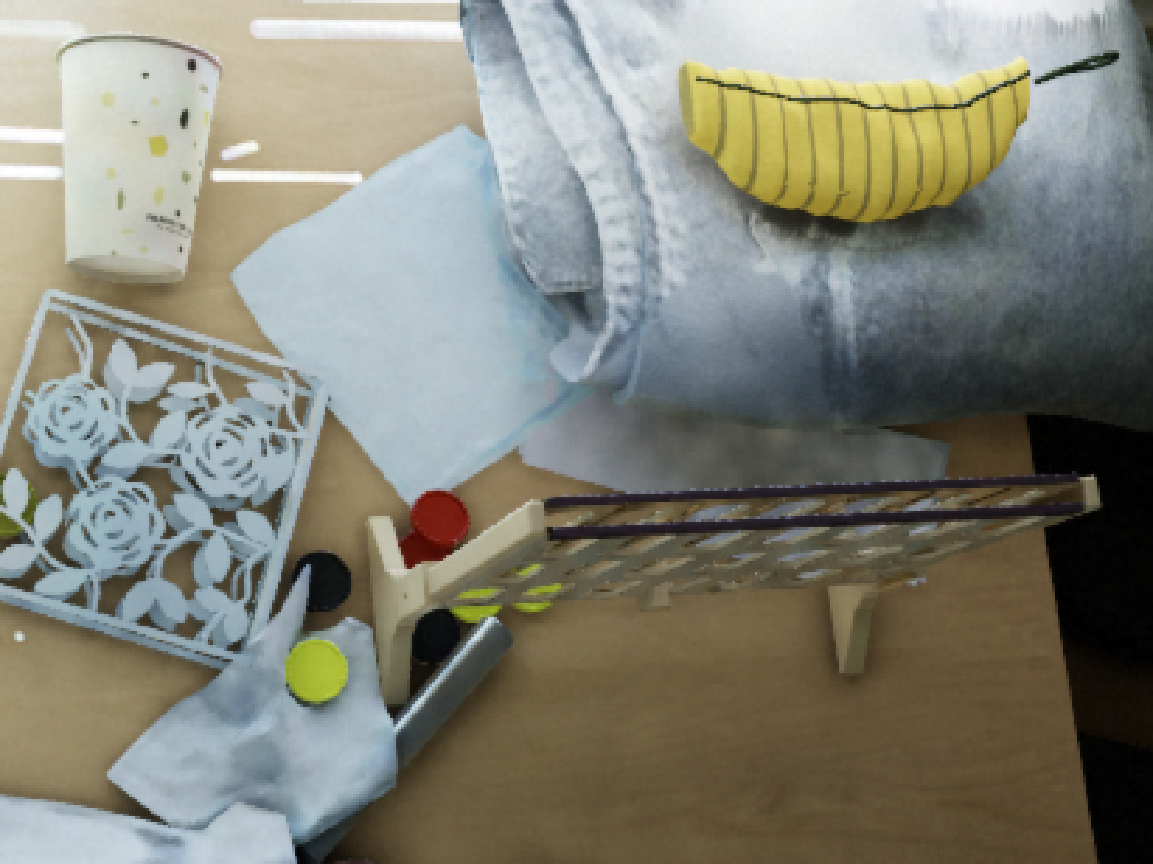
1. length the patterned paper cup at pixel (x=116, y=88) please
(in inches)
~5.1 in.
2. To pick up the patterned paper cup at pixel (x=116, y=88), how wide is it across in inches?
~2.8 in.
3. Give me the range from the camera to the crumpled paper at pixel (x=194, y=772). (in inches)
~37.3 in.
